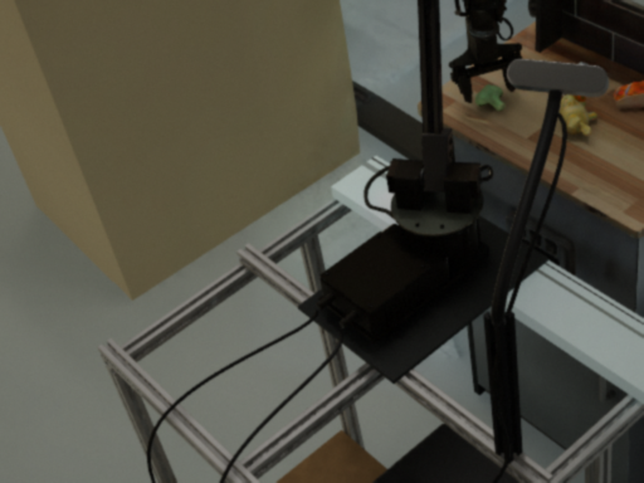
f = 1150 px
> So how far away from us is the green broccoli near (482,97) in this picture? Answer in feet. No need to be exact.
5 ft.
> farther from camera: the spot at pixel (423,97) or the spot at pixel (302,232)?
The spot at pixel (302,232).
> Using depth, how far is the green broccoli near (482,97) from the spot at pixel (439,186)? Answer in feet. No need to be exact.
1 ft.
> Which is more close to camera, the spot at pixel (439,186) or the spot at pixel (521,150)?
The spot at pixel (439,186).
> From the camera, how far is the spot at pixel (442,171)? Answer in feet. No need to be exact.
4 ft.
